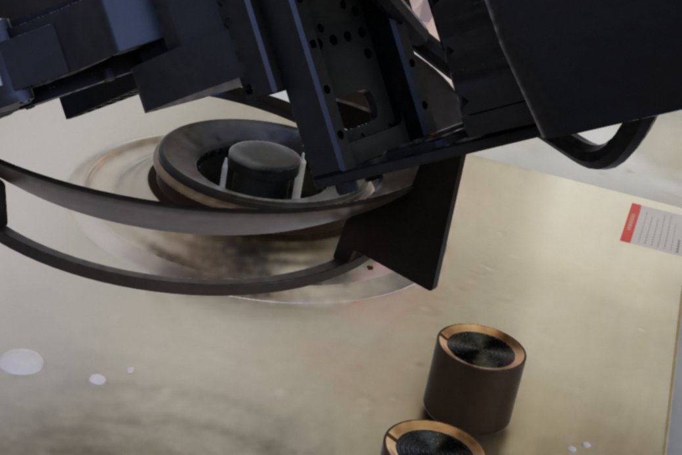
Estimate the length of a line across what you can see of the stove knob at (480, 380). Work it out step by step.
Real size ≈ 4.0 cm
Edge pixels: (429, 368), (518, 390)
Size in pixels = √((518 − 429)² + (390 − 368)²) = 92 px
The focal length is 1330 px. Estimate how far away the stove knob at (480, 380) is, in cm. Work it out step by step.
Distance from the camera = focal length × real size / size in pixels = 1330 × 4.0 / 92 = 57.8 cm
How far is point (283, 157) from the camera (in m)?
0.769
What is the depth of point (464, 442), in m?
0.524
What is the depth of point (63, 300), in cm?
65.3
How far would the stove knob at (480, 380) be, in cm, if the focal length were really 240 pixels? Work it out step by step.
Distance from the camera = focal length × real size / size in pixels = 240 × 4.0 / 92 = 10.4 cm
